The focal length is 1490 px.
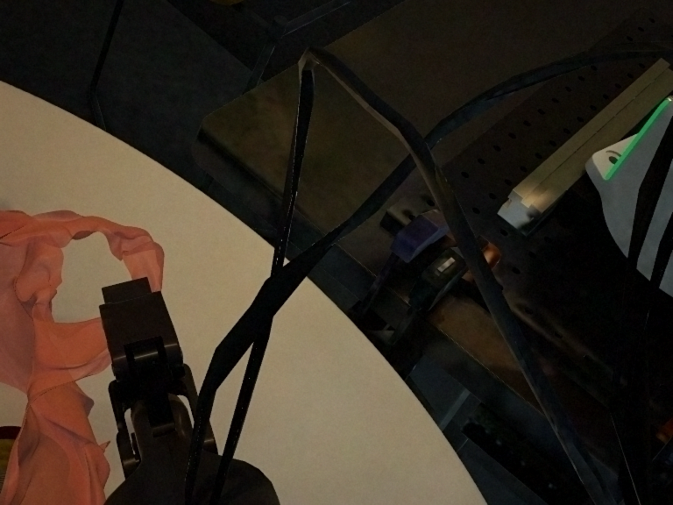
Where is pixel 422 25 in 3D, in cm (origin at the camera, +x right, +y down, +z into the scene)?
(7.0, -18.5, 121.3)

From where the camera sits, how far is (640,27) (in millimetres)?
1321

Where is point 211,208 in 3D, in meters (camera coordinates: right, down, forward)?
(-0.077, -0.027, 0.916)

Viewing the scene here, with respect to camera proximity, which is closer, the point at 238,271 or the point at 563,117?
the point at 238,271

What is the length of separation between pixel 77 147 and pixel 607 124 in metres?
0.445

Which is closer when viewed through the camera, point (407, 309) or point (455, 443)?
point (407, 309)

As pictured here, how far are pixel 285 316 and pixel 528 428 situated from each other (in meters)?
0.196

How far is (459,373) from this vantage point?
982 millimetres

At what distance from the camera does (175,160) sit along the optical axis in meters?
2.599

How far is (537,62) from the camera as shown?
1.241m

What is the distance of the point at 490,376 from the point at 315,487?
20.4 centimetres

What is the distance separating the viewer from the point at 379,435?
0.844 m

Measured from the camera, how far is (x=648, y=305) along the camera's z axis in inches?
22.81

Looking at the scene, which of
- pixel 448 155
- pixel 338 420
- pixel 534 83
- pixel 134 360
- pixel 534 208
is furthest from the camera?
pixel 448 155

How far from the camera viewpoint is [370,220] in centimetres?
102.4

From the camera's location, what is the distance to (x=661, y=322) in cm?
104.8

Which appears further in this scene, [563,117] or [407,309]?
[563,117]

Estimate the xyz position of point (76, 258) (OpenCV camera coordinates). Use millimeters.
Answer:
(-149, 3, 849)

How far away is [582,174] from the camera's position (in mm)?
1089

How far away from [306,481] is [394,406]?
3.36 inches

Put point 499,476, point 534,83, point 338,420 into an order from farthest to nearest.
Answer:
point 499,476
point 338,420
point 534,83

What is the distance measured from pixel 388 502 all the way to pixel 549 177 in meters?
0.349

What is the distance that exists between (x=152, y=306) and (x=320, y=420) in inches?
10.09
